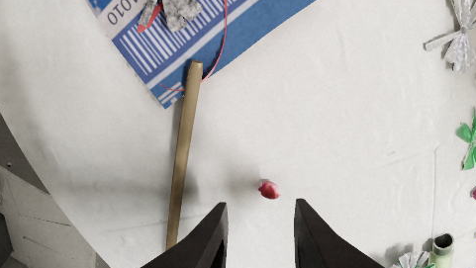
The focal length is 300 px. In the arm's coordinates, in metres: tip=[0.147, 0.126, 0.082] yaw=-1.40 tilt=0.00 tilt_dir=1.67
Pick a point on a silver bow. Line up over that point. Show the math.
Silver bow: pixel (175, 2)
Spot straight below the gripper: (261, 190)
Offset right in the picture: about -0.027 m
Offset up in the picture: about 0.077 m
Picture right, in the arm's axes = (cos(yaw), sin(yaw)) = (cos(-1.40), sin(-1.40)) = (0.170, -0.985)
Picture up, in the arm's axes = (-sin(yaw), cos(yaw)) = (0.985, 0.170)
Move = offset right * picture right + offset up * picture up = -0.027 * (0.170, -0.985) + 0.077 * (0.985, 0.170) = (0.071, 0.040) m
Goal = tip + move = (0.147, 0.126) + (0.071, 0.040) = (0.218, 0.166) m
Length of the move = sqrt(0.071^2 + 0.040^2) = 0.081 m
Lined up to begin with (within 0.02 m)? 0.081 >= 0.02, so no
